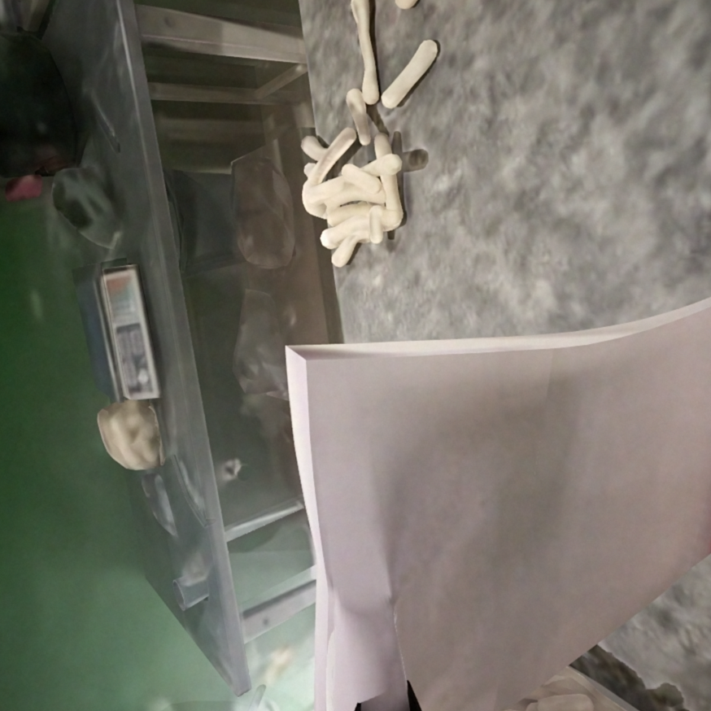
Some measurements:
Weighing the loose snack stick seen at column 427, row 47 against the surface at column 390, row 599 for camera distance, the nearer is the surface at column 390, row 599.
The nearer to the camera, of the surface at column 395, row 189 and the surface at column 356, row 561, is the surface at column 356, row 561.
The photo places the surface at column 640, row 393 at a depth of 12.2 centimetres.
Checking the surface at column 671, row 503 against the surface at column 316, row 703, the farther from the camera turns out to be the surface at column 671, row 503.
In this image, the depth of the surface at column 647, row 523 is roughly 14.6 centimetres.
